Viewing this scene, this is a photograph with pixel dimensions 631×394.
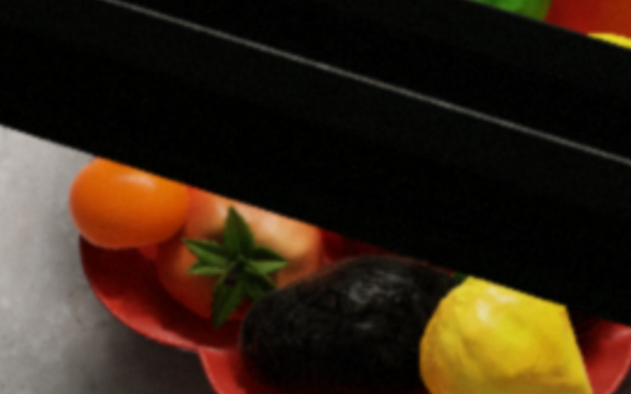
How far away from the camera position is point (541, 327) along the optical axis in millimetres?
1722

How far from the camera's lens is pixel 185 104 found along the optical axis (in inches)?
28.69

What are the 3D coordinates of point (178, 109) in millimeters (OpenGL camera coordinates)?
(-20, 13, -731)

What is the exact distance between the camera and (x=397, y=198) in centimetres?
73.7

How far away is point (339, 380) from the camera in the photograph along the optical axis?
175.5 cm

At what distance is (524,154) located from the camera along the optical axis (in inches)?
28.08

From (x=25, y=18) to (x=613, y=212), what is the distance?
0.311 feet

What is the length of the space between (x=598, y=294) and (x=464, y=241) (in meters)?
0.02

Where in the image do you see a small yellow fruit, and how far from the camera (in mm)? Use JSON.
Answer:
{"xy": [497, 373], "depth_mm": 1714}

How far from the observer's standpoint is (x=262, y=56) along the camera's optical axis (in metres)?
0.73

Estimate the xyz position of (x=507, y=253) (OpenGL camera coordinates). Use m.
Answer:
(0.029, -0.008, -0.727)

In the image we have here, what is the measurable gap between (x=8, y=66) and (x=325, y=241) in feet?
3.46

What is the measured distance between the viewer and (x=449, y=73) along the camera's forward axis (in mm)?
731

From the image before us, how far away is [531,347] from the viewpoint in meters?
1.72

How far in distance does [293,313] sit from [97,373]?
102mm
